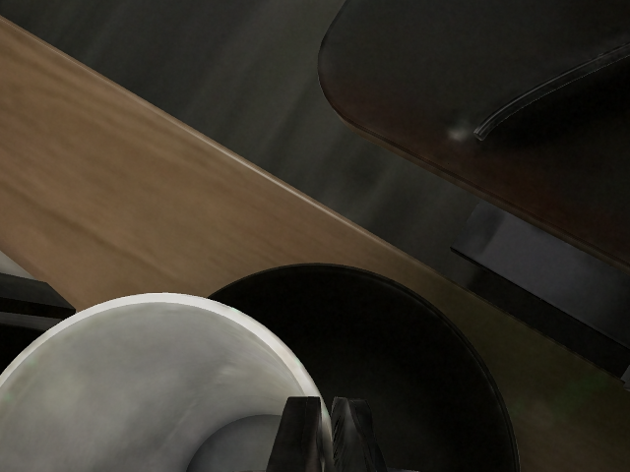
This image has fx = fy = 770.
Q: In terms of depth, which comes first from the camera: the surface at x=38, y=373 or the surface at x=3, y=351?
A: The surface at x=38, y=373, by the look of it.
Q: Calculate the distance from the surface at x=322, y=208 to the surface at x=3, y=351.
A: That's roughly 16.9 centimetres.
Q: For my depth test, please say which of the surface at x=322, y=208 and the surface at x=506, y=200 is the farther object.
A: The surface at x=322, y=208.
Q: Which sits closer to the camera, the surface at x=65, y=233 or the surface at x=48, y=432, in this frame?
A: It's the surface at x=48, y=432.
